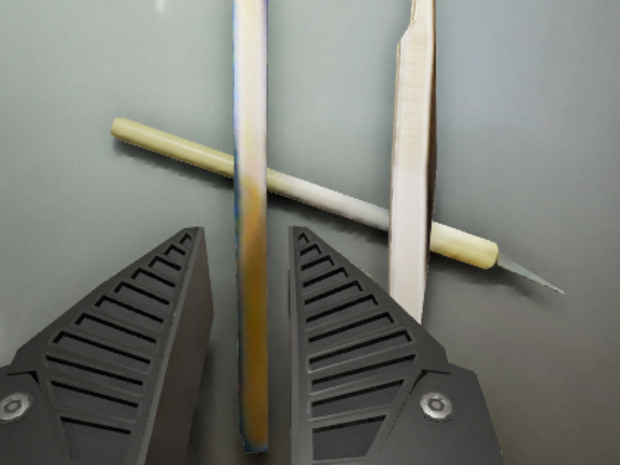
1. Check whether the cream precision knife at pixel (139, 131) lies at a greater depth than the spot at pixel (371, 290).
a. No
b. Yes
b
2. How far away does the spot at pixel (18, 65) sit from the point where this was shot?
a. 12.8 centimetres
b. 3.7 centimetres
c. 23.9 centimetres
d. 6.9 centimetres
a
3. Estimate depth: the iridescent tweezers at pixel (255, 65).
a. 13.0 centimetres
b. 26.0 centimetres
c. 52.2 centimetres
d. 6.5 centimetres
a
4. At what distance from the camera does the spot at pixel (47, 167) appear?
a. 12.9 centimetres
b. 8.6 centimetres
a
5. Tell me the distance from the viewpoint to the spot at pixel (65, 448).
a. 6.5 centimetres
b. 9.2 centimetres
a
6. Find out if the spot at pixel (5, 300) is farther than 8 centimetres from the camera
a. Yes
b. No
a
